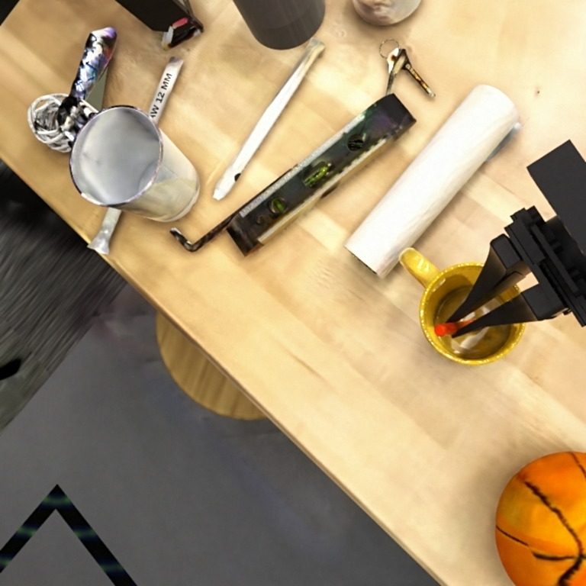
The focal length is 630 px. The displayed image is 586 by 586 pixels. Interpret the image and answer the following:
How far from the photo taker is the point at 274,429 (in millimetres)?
1671

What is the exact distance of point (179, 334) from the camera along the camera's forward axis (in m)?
1.054

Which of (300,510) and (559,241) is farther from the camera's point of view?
(300,510)

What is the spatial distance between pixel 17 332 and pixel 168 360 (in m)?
1.109

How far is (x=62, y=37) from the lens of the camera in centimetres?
80.8

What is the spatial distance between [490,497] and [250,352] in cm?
28.0

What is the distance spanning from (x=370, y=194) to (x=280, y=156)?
11.3 centimetres

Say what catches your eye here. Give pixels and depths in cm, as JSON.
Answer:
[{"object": "small black spirit level", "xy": [382, 132], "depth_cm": 65.2}, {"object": "whitish grey cup", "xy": [110, 159], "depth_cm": 68.8}, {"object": "white paper roll", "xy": [474, 123], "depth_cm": 59.4}]

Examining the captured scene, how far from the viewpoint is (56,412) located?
73.85 inches

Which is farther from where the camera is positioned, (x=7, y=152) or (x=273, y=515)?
(x=273, y=515)

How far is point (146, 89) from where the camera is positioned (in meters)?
0.763

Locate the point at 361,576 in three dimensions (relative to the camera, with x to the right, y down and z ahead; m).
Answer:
(0.169, 0.701, 1.556)

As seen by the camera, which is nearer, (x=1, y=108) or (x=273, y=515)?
(x=1, y=108)

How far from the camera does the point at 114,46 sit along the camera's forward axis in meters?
0.776

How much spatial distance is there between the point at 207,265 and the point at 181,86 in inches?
8.70

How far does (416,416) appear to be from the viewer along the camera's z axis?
0.626 m

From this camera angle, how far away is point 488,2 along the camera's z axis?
0.661m

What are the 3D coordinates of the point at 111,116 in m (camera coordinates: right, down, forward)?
(-0.186, -0.181, 0.644)
